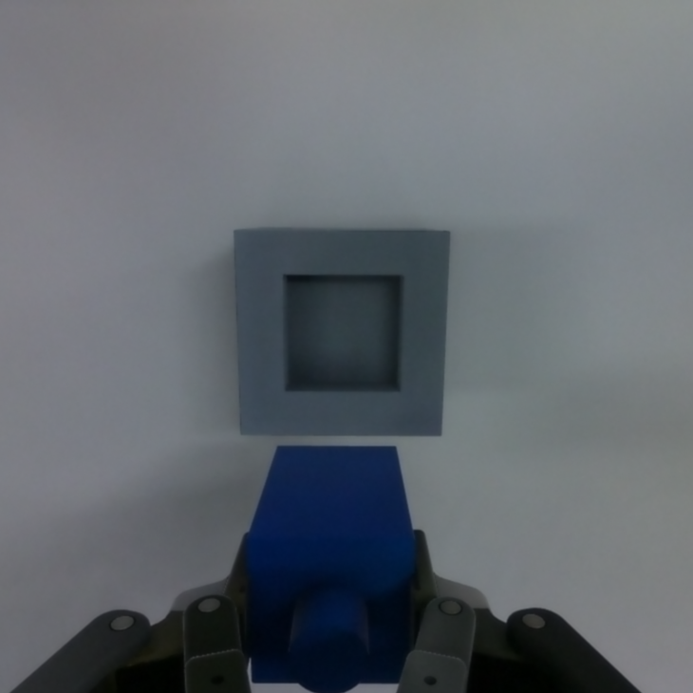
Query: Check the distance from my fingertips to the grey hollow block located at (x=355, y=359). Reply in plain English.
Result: The grey hollow block located at (x=355, y=359) sits 0.112 metres from the gripper's fingertips.
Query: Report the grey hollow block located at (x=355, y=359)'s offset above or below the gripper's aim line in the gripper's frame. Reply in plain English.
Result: In the gripper frame, the vertical correction needed to align with the grey hollow block located at (x=355, y=359) is 0.041 metres up.
